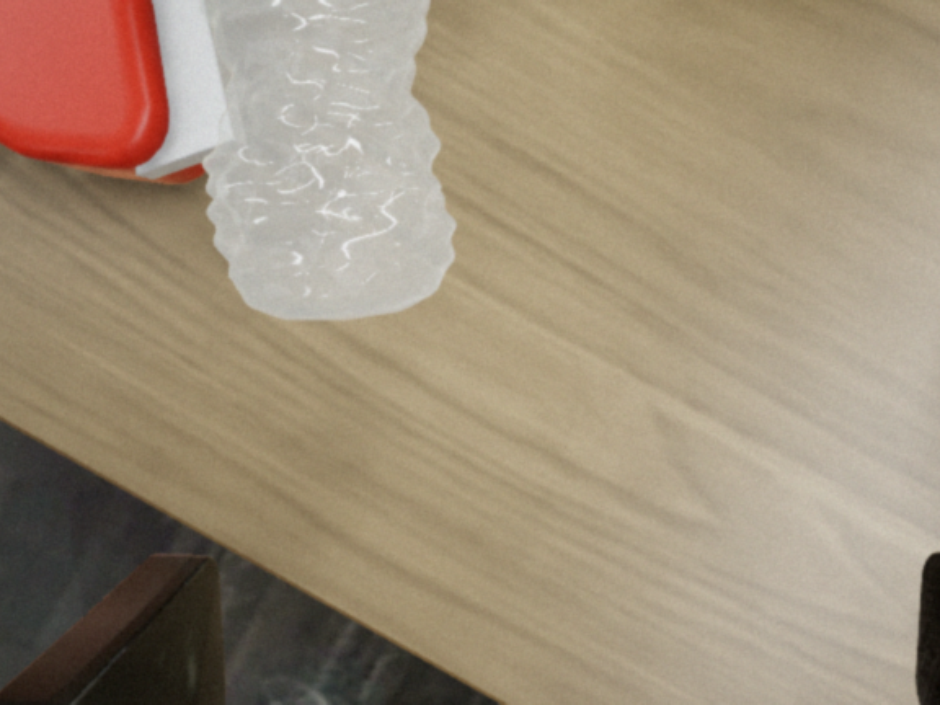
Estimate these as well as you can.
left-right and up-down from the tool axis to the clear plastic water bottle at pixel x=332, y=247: 2.0 inches left and 1.7 inches up
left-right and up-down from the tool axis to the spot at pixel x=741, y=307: 2.5 inches right and 1.0 inches up
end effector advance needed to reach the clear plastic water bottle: 4.0 inches
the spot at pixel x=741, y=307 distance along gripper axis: 6.2 inches
